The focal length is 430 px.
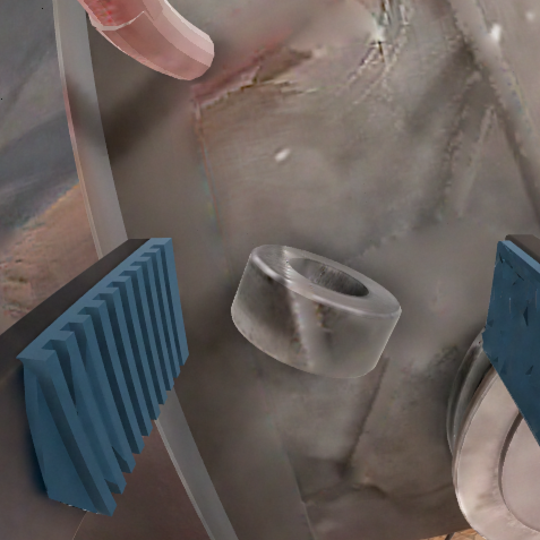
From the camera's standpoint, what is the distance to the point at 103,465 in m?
0.047

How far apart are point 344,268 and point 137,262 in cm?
7.6

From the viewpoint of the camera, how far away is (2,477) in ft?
0.105

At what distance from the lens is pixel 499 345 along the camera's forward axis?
0.215 ft

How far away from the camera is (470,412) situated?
10.3cm

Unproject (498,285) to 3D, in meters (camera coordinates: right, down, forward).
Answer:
(0.040, 0.003, 0.067)

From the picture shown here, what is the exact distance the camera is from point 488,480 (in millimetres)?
105

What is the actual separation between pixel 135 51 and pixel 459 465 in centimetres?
14.0

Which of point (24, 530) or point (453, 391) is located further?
point (453, 391)

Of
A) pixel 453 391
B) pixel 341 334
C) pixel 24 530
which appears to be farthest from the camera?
pixel 453 391

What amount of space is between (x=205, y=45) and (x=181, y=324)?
0.269 feet

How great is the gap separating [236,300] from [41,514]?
77 mm

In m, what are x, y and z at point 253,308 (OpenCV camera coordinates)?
(-0.004, 0.009, 0.101)

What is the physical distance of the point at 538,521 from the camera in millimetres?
103

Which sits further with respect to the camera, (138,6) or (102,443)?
(138,6)

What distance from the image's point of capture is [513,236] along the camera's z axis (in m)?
0.066

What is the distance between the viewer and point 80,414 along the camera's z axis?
0.144 ft

